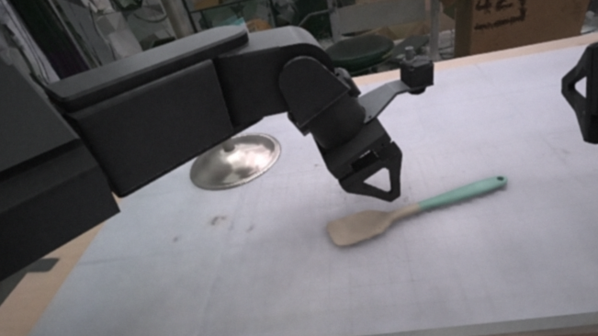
> From the camera's point of view, which is nearer: the steel utensil stand seen at (232,172) or the green handled beige spatula seen at (366,222)?
The green handled beige spatula.
> Work out how far the spot at pixel (42,266) is from the camera's viewpoint. A rough figure will do.
0.50m.
> I'd like the distance from the camera to the spot at pixel (404,174). A rough figure will do.
0.45m.
